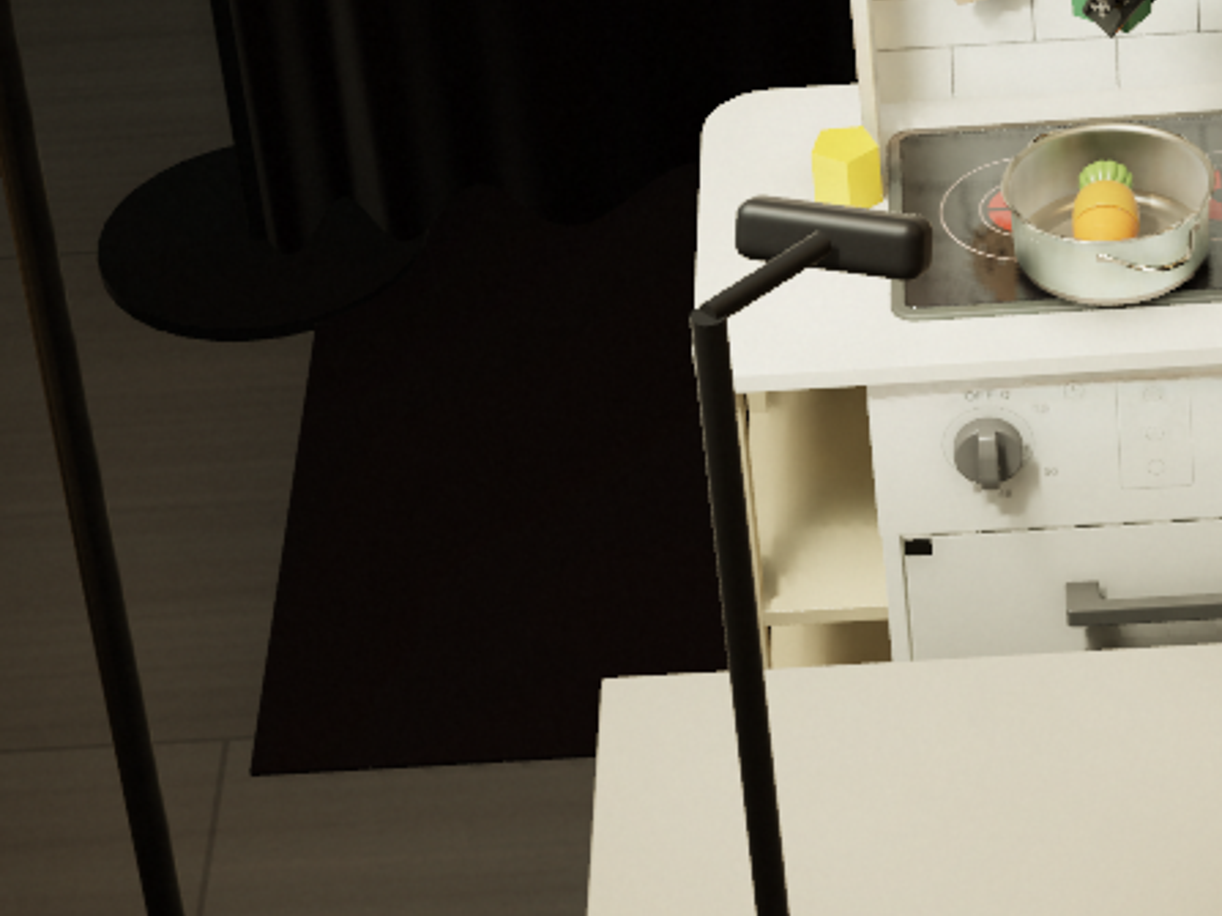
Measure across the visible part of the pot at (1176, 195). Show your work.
Real size ~ 11.1 cm
Edges: (1011, 214), (1207, 214)
Apparent size = 1207 - 1011 = 196 px
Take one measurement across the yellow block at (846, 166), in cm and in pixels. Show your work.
Real size ~ 3.9 cm
Edges: (812, 166), (879, 166)
Apparent size = 879 - 812 = 67 px
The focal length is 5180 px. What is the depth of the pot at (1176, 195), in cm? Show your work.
Depth = focal length * real size / apparent size = 5180 * 11.1 / 196 = 293.4 cm
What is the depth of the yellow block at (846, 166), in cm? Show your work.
Depth = focal length * real size / apparent size = 5180 * 3.9 / 67 = 301.5 cm
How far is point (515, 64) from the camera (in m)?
3.96
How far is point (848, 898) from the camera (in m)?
2.73
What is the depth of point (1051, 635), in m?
3.03
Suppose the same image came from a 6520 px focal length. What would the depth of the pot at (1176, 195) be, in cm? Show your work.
Depth = focal length * real size / apparent size = 6520 * 11.1 / 196 = 369.2 cm
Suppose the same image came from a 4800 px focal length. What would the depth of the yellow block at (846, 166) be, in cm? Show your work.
Depth = focal length * real size / apparent size = 4800 * 3.9 / 67 = 279.4 cm
